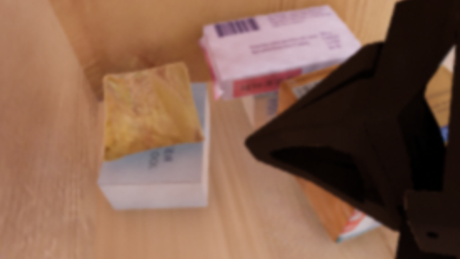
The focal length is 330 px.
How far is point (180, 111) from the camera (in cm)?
20.7
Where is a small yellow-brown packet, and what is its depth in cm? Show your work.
Location: (141, 95)
Opposite edges: (106, 118), (192, 100)
Span in the image = sqrt((192 - 106)^2 + (118 - 100)^2) = 88 px
Physical span: about 5.7 cm
Distance from the camera = focal length * physical span / span in the image = 330 * 5.7 / 88 = 21.4 cm
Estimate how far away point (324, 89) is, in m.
0.127
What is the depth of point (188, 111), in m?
0.210
